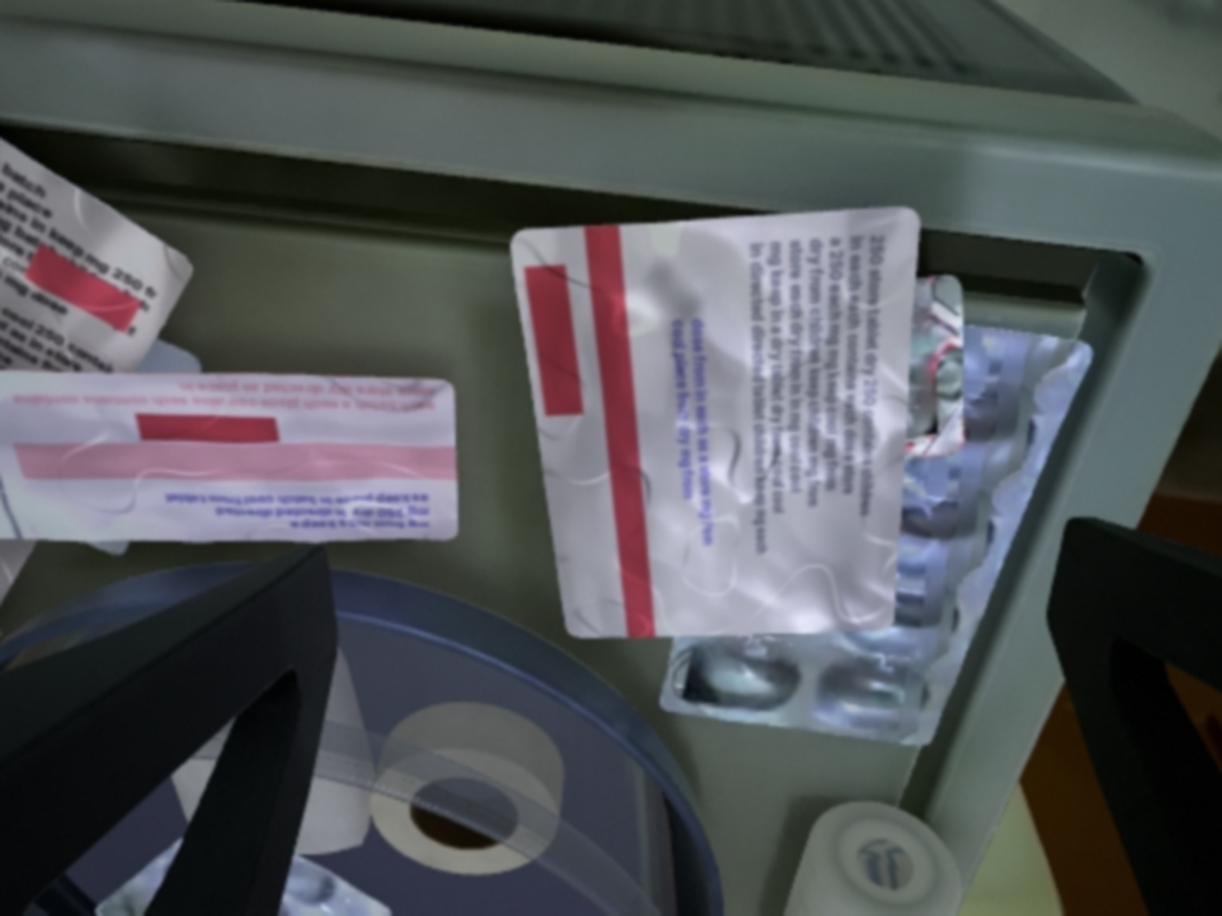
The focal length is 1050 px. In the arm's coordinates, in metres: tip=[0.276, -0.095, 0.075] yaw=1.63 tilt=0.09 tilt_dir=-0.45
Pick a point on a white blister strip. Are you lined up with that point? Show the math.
White blister strip: pixel (55, 435)
Where the gripper would land: (685, 304)
Gap right in the image ≈ -0.120 m
Gap up in the image ≈ -0.030 m
Image right, in the arm's axes = (cos(yaw), sin(yaw)) = (cos(1.63), sin(1.63)) = (-0.059, 0.998)
Image up, in the arm's axes = (-sin(yaw), cos(yaw)) = (-0.998, -0.059)
Move = gap right * image right + gap up * image up = -0.120 * (-0.059, 0.998) + (-0.030) * (-0.998, -0.059) = (0.037, -0.118) m
Goal = tip + move = (0.276, -0.095) + (0.037, -0.118) = (0.313, -0.213) m
Distance to move = sqrt(0.037^2 + (-0.118)^2) = 0.124 m
Lined up (within 0.02 m)? 0.124 >= 0.02, so no
